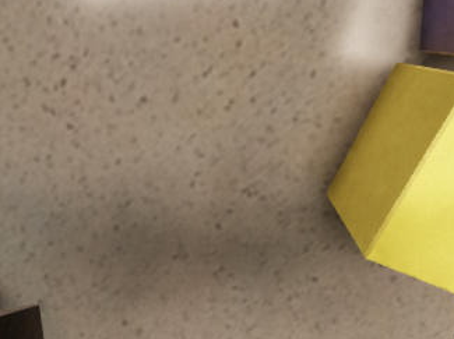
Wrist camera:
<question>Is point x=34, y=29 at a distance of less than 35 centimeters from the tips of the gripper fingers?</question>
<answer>Yes</answer>
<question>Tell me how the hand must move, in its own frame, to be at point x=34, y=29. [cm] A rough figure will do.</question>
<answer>Left by 7 centimeters, up by 6 centimeters, forward by 10 centimeters.</answer>
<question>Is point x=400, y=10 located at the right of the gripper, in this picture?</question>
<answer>Yes</answer>
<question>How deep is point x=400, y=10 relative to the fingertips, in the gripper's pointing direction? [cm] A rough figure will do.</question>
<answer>About 10 centimeters.</answer>
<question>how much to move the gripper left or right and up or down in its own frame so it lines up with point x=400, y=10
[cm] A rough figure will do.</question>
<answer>Right by 6 centimeters, up by 7 centimeters.</answer>
